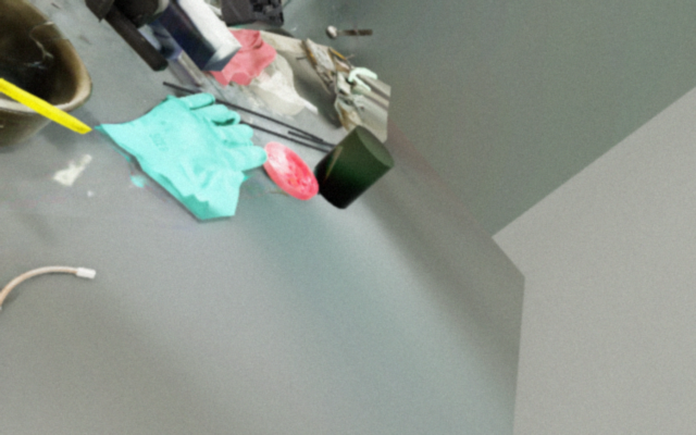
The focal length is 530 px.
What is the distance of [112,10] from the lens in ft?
1.570

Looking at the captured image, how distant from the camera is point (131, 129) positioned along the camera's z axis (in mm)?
590

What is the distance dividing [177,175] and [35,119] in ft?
0.582

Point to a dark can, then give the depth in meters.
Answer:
(343, 185), 0.848 meters

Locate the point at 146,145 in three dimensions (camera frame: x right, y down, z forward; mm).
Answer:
(-224, -80, 587)

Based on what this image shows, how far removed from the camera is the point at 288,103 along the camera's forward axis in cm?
94.3

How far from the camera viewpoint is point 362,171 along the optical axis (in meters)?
0.834

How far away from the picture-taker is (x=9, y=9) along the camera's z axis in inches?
19.21

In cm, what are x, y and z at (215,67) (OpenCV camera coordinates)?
(-19.0, -21.5, 75.9)

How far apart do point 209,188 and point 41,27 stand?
225mm

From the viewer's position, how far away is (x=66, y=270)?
1.349 feet

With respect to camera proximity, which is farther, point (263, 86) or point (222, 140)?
point (263, 86)

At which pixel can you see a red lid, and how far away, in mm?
(298, 184), 819 mm

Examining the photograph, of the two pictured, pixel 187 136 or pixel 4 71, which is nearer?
pixel 4 71

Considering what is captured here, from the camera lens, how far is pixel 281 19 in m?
0.489

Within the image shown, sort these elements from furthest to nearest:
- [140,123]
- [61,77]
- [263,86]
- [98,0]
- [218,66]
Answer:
[263,86] > [218,66] > [140,123] > [61,77] > [98,0]

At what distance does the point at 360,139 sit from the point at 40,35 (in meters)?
0.450

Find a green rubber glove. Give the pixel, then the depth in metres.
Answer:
(212, 141), 0.678 metres

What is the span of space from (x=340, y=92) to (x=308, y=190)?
1.768ft

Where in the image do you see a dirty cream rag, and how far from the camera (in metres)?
(281, 79), 0.944 metres

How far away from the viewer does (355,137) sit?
830 millimetres
